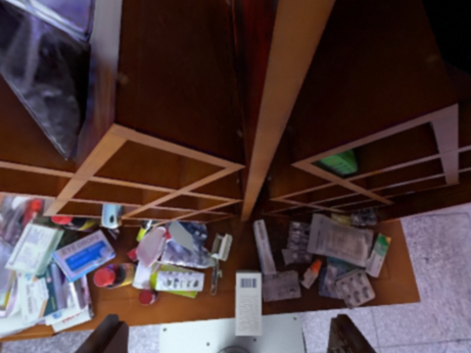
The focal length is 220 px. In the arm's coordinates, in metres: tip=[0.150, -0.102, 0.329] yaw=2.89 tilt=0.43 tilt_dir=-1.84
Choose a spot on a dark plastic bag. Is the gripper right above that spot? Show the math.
Dark plastic bag: pixel (20, 37)
Going straight down, the gripper lands at: (234, 266)
Error right in the image: about -0.143 m
Error up in the image: about 0.175 m
Image right, in the arm's axes = (cos(yaw), sin(yaw)) = (cos(2.89), sin(2.89)) = (-0.969, 0.249)
Image up, in the arm's axes = (-sin(yaw), cos(yaw)) = (-0.249, -0.969)
Move = error right * image right + error up * image up = -0.143 * (-0.969, 0.249) + 0.175 * (-0.249, -0.969) = (0.095, -0.205) m
New position = tip + move = (0.150, -0.102) + (0.095, -0.205) = (0.245, -0.307) m
Distance to move = sqrt(0.095^2 + (-0.205)^2) = 0.226 m
Lined up (within 0.02 m)? 0.226 >= 0.02, so no
